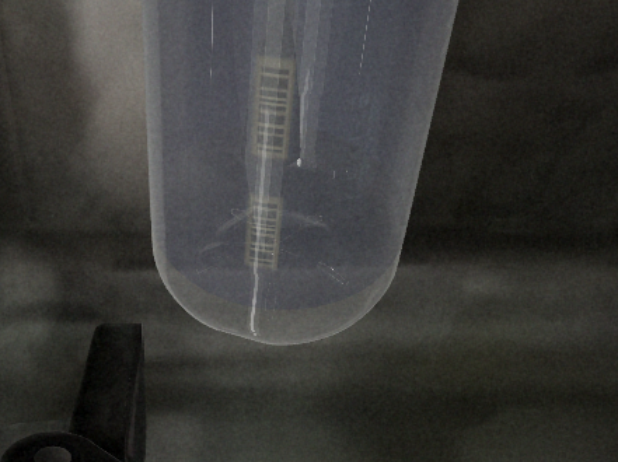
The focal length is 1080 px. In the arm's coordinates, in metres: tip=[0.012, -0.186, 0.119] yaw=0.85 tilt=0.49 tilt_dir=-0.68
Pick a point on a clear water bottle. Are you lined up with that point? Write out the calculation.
Clear water bottle: pixel (306, 112)
Spot straight below the gripper: (366, 50)
Gap right in the image ≈ -0.012 m
Gap up in the image ≈ -0.016 m
Image right, in the arm's axes = (cos(yaw), sin(yaw)) = (cos(0.85), sin(0.85)) = (0.660, 0.751)
Image up, in the arm's axes = (-sin(yaw), cos(yaw)) = (-0.751, 0.660)
Move = gap right × image right + gap up × image up = -0.012 × (0.660, 0.751) + (-0.016) × (-0.751, 0.660) = (0.004, -0.020) m
New position = tip + move = (0.012, -0.186) + (0.004, -0.020) = (0.016, -0.206) m
Length of the move = √(0.004² + (-0.020)²) = 0.02040 m
Lined up (within 0.02 m)? 0.02040 ≥ 0.02, so no
